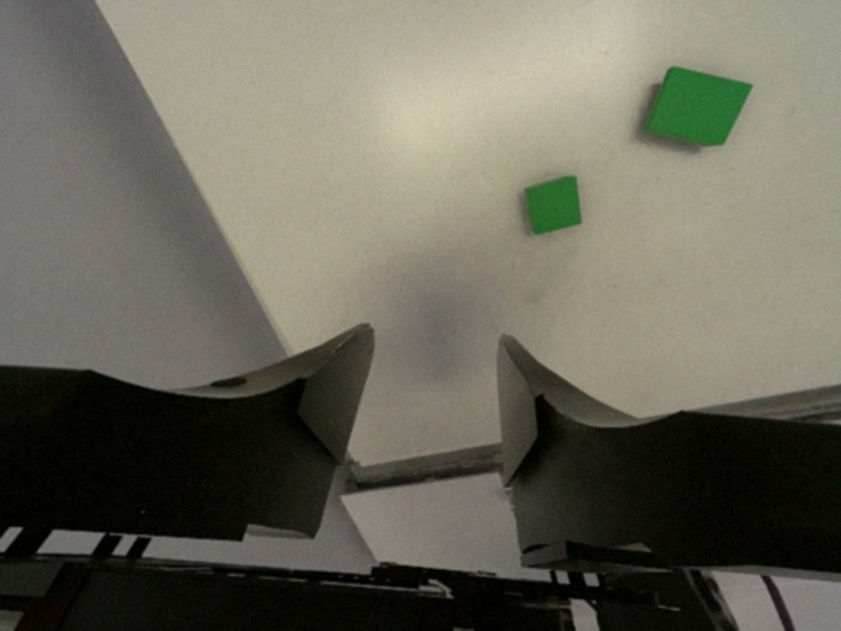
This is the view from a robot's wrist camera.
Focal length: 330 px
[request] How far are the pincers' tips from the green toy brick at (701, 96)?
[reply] approx. 8.4 inches
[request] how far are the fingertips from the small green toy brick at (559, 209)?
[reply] approx. 5.6 inches
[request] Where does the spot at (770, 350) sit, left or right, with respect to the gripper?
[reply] right
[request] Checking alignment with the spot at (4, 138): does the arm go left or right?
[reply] left
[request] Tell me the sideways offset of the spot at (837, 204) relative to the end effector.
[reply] right: 10.7 inches
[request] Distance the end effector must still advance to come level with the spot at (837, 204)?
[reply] approx. 5.5 inches
